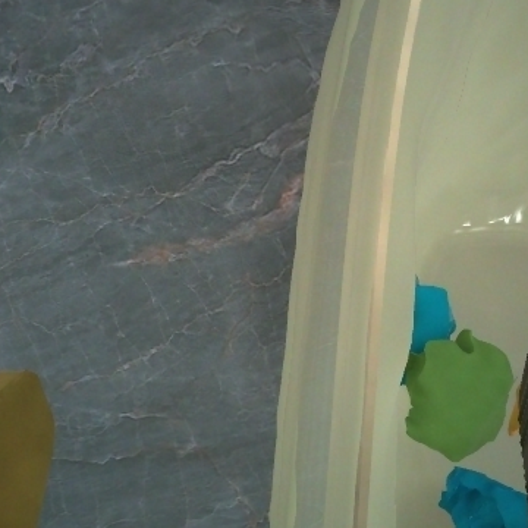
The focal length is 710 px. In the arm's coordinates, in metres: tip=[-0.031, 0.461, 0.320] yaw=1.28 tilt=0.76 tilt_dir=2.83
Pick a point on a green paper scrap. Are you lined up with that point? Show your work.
Green paper scrap: pixel (452, 415)
Where the gripper would land if lowered straight down: (305, 336)
Error right in the image ≈ 0.063 m
Error up in the image ≈ -0.032 m
Image right, in the arm's axes = (cos(yaw), sin(yaw)) = (cos(1.28), sin(1.28)) = (0.287, 0.958)
Image up, in the arm's axes = (-sin(yaw), cos(yaw)) = (-0.958, 0.287)
Move = error right × image right + error up × image up = 0.063 × (0.287, 0.958) + (-0.032) × (-0.958, 0.287) = (0.049, 0.051) m
Target = tip + move = (-0.031, 0.461) + (0.049, 0.051) = (0.018, 0.512) m
Length of the move = √(0.049² + 0.051²) = 0.071 m
Lined up (within 0.02 m)? 0.071 ≥ 0.02, so no
